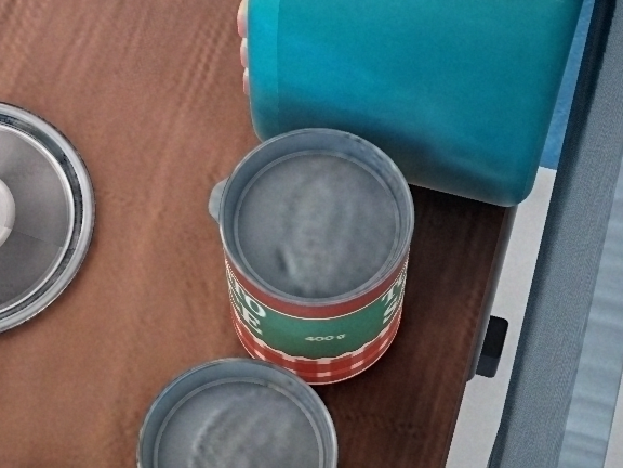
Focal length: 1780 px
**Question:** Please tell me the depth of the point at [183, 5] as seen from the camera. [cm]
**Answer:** Approximately 72.1 centimetres.

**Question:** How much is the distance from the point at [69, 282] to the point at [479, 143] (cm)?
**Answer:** Looks like 16.9 centimetres.

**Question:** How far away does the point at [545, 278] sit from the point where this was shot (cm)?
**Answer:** Estimated at 62.4 centimetres.

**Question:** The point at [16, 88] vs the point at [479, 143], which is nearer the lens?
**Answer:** Looks like the point at [479, 143].

